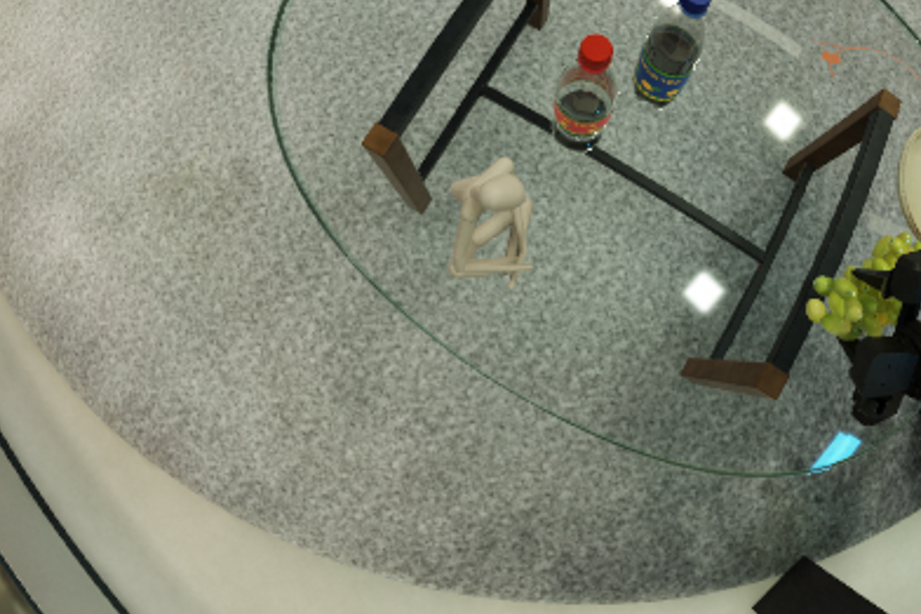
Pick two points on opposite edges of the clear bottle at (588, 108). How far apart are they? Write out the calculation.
True span ~ 5.6 cm
Endpoints: (554, 101), (610, 113)
Apparent span = sqrt((610 - 554)**2 + (113 - 101)**2) = 57 px
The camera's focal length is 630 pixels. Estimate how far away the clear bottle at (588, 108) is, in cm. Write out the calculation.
Depth = focal length * true span / apparent span = 630 * 5.6 / 57 = 61.9 cm
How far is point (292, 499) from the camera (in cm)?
108.0
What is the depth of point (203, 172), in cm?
122.3
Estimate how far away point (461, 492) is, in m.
1.04
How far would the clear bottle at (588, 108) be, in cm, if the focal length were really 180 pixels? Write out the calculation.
Depth = focal length * true span / apparent span = 180 * 5.6 / 57 = 17.7 cm
